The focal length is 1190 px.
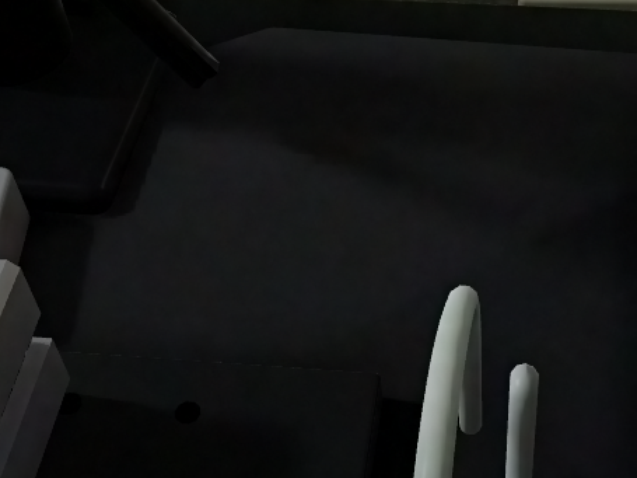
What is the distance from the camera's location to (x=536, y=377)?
17.6 centimetres

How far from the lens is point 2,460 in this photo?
0.733ft

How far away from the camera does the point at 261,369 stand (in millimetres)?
254

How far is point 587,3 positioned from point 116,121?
56.6 cm

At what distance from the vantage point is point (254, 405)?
248 mm

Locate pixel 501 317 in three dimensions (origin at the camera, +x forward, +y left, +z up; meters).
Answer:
(0.267, -0.041, -0.018)

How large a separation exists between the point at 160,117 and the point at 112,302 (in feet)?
0.197

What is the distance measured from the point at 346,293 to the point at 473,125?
62 millimetres

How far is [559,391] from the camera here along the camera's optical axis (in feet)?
0.832

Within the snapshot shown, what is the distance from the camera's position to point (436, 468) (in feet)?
0.449

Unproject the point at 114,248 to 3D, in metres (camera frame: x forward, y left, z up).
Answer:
(0.291, 0.048, -0.002)

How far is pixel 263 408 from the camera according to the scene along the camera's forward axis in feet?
0.811

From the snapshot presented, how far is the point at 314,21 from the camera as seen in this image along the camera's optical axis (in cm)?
34.6

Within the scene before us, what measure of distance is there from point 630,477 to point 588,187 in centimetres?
7.9

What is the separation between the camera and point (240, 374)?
0.253m

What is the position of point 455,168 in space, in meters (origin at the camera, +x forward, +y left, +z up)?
(0.297, -0.034, 0.018)
